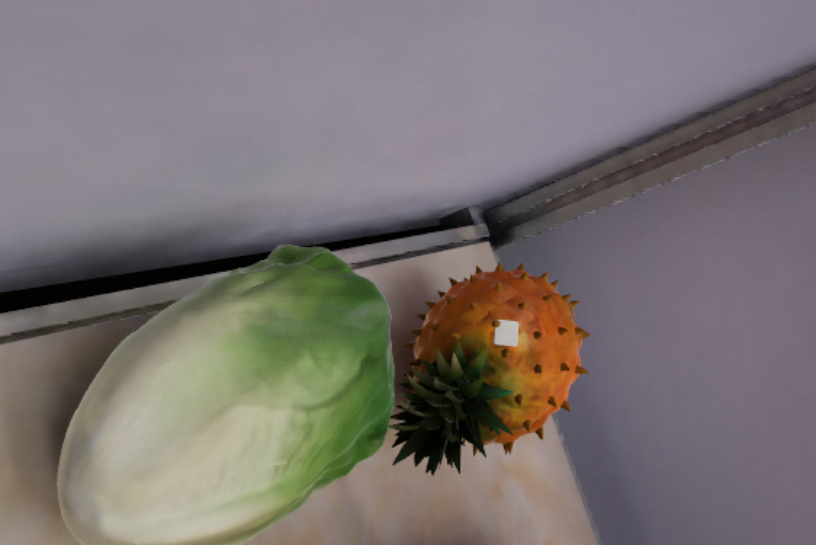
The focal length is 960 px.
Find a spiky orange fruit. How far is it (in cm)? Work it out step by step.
Pixel: (497, 334)
Edge pixels: (415, 356), (569, 388)
Span in the image = √((569 − 415)² + (388 − 356)²) = 157 px
Physical span ≈ 8.8 cm
Depth = focal length × physical span / span in the image = 960 × 8.8 / 157 = 53.8 cm
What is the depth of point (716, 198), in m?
0.666
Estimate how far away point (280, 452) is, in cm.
39.3
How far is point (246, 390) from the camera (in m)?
0.382
